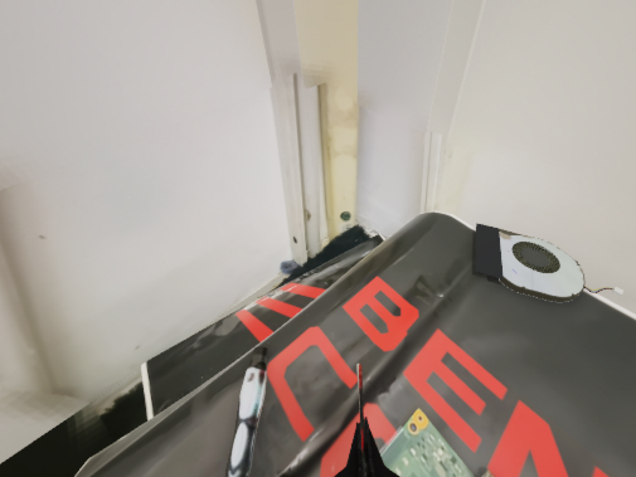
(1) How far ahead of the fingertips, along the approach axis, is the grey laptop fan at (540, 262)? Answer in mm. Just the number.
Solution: 130
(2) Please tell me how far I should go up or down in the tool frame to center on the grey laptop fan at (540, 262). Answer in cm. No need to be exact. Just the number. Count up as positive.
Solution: +6
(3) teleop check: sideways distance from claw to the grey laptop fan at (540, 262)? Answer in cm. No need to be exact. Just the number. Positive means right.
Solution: +20
